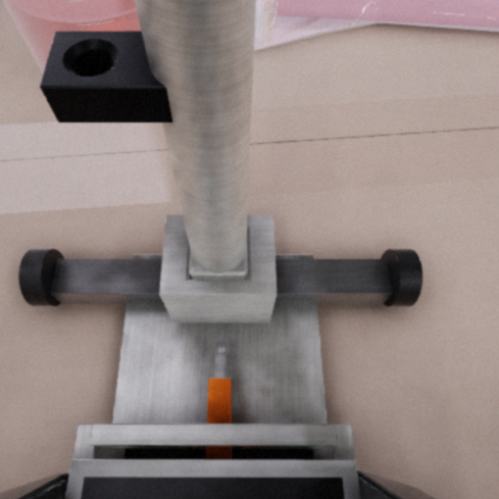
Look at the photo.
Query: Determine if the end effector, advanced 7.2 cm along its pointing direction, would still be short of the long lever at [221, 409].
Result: Nope.
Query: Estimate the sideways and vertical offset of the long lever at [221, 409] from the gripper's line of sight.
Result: Adjust 0.1 cm right and 0.3 cm up.
